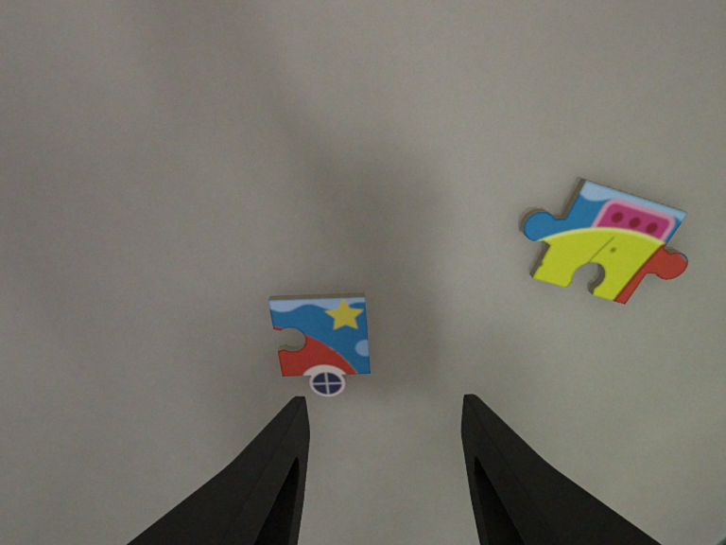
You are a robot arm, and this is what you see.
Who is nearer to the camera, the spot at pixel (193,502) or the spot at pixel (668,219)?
The spot at pixel (193,502).
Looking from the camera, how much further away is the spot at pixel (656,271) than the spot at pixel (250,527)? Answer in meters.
0.045 metres.
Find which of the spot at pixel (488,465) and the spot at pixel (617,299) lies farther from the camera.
The spot at pixel (617,299).
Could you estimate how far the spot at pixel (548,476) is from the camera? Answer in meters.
0.067 metres.
